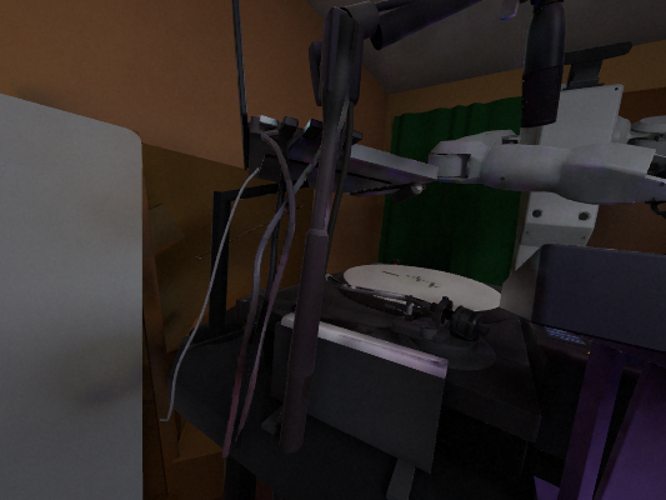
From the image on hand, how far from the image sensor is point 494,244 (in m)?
1.92

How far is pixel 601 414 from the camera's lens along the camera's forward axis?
0.461 feet

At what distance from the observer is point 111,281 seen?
0.71 meters

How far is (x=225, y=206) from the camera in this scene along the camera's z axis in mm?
420

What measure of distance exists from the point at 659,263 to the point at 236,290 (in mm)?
1489

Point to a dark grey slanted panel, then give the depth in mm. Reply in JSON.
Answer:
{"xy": [362, 405], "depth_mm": 239}

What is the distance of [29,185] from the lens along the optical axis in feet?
2.00

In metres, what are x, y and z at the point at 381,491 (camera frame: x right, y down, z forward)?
(0.043, 0.197, 0.200)

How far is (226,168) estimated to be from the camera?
50.01 inches

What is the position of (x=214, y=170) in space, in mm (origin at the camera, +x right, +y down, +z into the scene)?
(-531, -369, 1228)

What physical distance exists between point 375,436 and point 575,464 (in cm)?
15.2

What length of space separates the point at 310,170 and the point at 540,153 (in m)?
0.55

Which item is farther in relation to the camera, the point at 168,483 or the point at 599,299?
the point at 168,483

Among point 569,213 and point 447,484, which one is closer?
point 447,484

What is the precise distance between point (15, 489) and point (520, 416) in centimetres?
100.3

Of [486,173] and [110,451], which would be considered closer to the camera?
[486,173]

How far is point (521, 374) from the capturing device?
0.712 feet

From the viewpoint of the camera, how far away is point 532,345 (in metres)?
0.27
